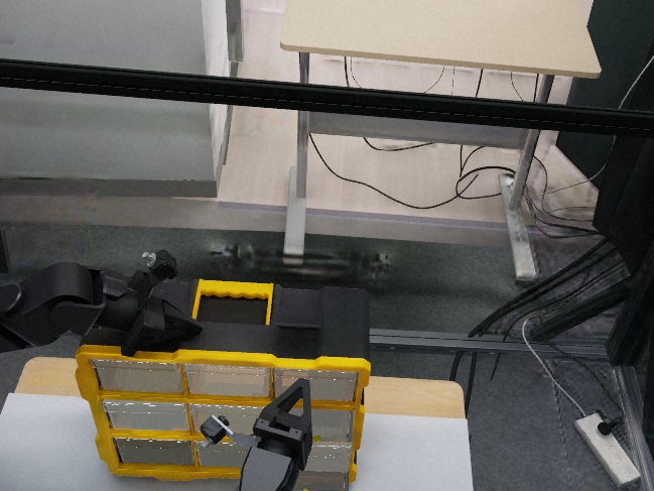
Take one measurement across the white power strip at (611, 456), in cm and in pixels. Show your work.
Actual size ≈ 22.1 cm
Opposite edges: (584, 417), (630, 483)
Size in the image = √((630 − 584)² + (483 − 417)²) = 80 px
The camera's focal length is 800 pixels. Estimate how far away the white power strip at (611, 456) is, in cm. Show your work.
Depth = focal length × actual size / size in the image = 800 × 22.1 / 80 = 221.0 cm
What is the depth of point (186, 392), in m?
1.144
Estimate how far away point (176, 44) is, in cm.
233.4
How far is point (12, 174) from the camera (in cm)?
260.7
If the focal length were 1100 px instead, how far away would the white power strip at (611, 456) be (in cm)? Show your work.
Depth = focal length × actual size / size in the image = 1100 × 22.1 / 80 = 303.9 cm
